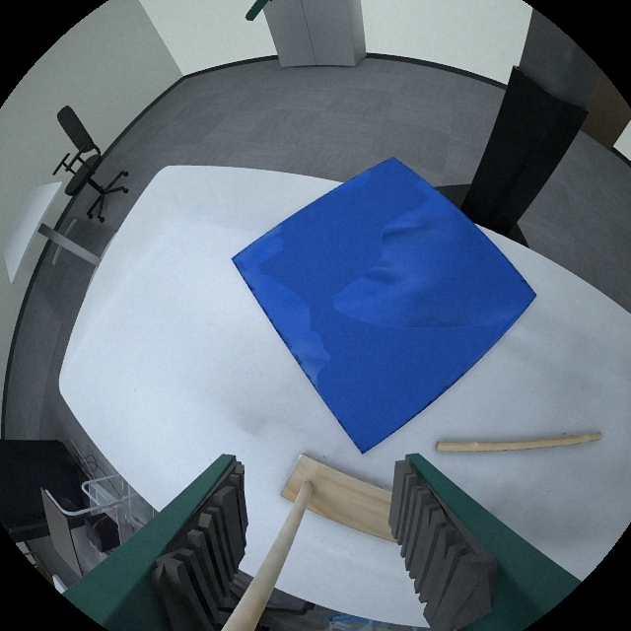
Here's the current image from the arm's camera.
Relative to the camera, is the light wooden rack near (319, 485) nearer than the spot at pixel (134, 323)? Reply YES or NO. YES
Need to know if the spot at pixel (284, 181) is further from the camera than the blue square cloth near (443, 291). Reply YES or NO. YES
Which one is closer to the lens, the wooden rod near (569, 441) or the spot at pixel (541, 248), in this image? wooden rod near (569, 441)
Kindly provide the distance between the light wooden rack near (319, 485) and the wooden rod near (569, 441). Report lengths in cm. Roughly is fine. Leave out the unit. 43
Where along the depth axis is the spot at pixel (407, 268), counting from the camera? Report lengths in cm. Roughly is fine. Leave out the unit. 39
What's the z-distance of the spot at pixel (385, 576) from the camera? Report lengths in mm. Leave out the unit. 262
